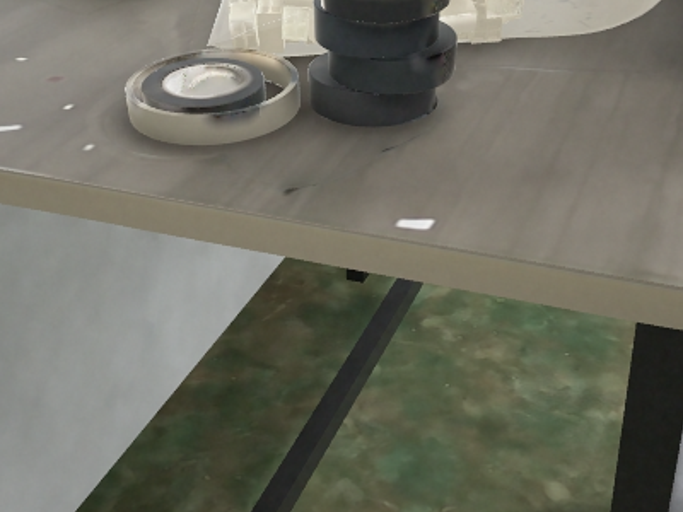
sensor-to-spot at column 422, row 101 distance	51.6 cm
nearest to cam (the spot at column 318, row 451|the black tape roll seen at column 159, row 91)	The black tape roll seen at column 159, row 91
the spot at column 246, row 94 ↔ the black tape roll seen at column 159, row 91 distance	4.2 cm
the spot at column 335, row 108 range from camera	51.3 cm
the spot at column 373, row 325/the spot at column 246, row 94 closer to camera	The spot at column 246, row 94
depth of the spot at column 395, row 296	142.5 cm
